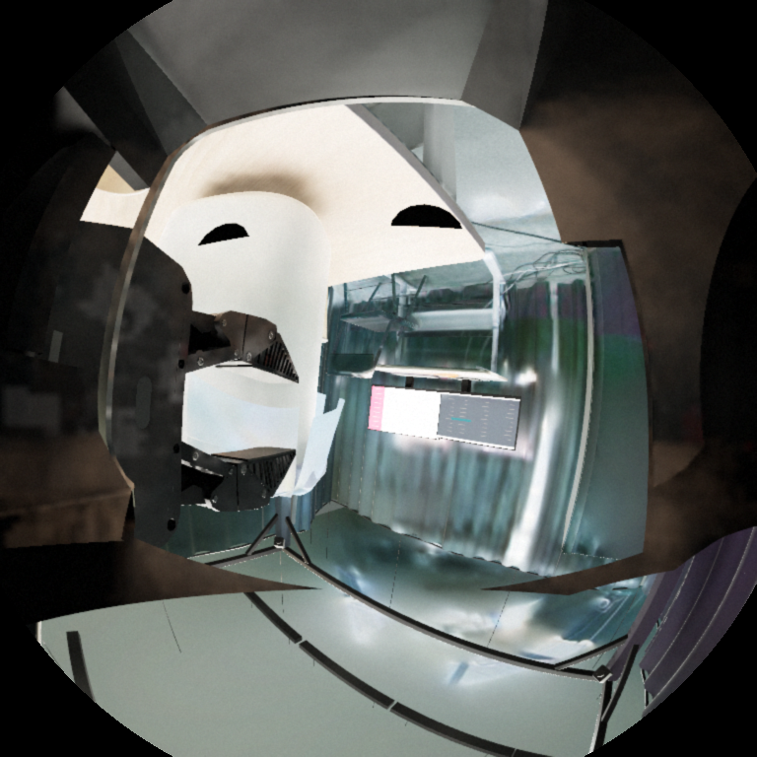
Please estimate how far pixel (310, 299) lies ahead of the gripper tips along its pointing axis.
Something like 2.9 cm.

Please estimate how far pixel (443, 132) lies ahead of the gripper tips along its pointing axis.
Something like 4.9 cm.

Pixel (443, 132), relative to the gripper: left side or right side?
Right, that's it.

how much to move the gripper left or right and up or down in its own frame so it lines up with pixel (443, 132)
Move the gripper 15.1 cm to the right and 35.8 cm up.

